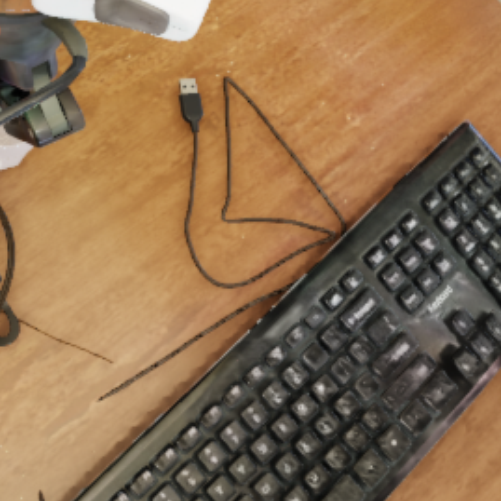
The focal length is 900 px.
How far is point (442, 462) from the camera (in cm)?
61.3
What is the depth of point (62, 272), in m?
0.60
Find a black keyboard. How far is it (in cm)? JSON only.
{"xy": [272, 481], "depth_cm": 56.2}
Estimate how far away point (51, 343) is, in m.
0.58
